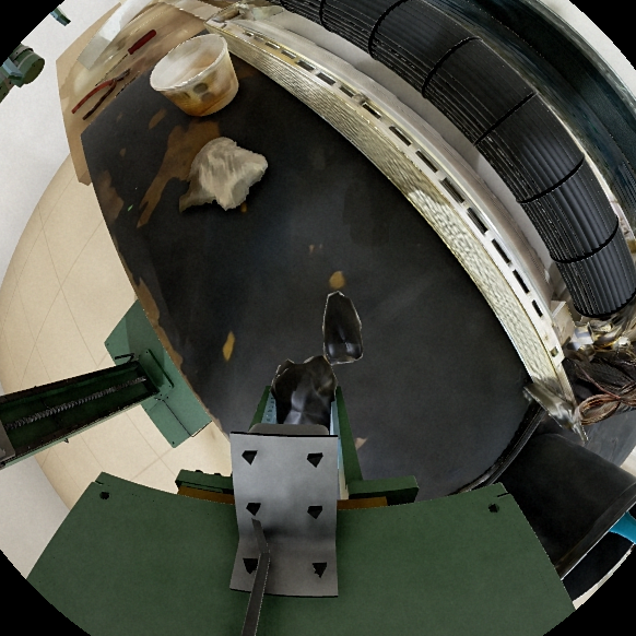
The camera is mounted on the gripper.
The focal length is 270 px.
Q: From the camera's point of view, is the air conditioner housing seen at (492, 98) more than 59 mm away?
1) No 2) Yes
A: 2
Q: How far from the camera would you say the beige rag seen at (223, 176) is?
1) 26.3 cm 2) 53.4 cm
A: 1
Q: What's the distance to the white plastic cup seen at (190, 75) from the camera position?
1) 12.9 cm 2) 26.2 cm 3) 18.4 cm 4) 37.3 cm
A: 2
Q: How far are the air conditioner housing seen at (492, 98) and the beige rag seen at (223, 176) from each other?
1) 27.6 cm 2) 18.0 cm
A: 1
